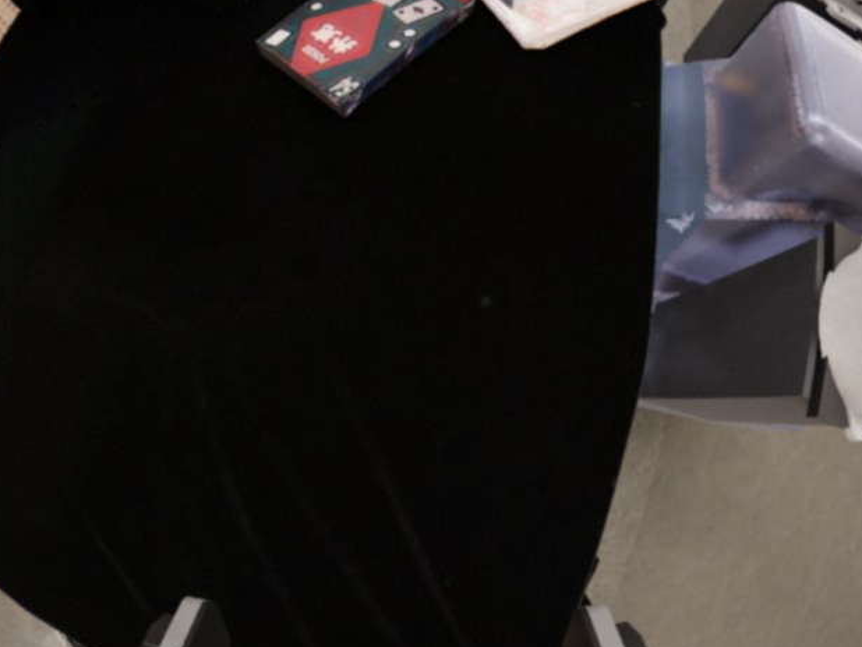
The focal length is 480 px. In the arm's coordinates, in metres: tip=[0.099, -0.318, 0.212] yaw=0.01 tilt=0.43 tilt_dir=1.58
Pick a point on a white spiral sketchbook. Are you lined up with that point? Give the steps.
White spiral sketchbook: pixel (592, 2)
Where the gripper would land: (405, 483)
Gap right in the picture ~ 0.158 m
Gap up in the picture ~ 0.371 m
Picture right, in the arm's axes = (cos(yaw), sin(yaw)) = (cos(0.01), sin(0.01)) = (1.000, 0.010)
Picture up, in the arm's axes = (-sin(yaw), cos(yaw)) = (-0.010, 1.000)
Move = gap right * picture right + gap up * picture up = 0.158 * (1.000, 0.010) + 0.371 * (-0.010, 1.000) = (0.154, 0.373) m
New position = tip + move = (0.099, -0.318) + (0.154, 0.373) = (0.253, 0.055) m
Length of the move = sqrt(0.154**2 + 0.373**2) = 0.404 m
Lined up (within 0.02 m)? 0.404 >= 0.02, so no
